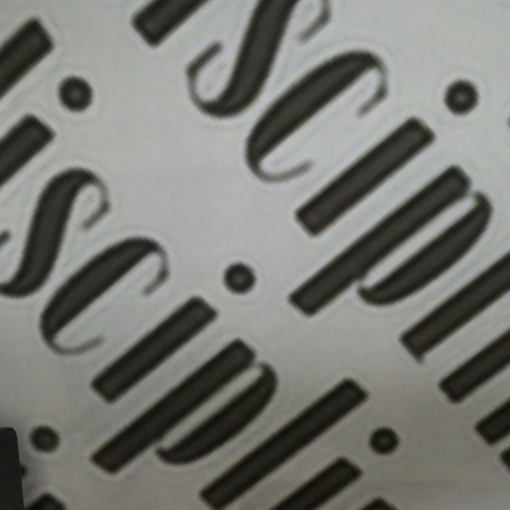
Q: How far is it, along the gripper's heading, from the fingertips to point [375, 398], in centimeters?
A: 0.7 centimeters
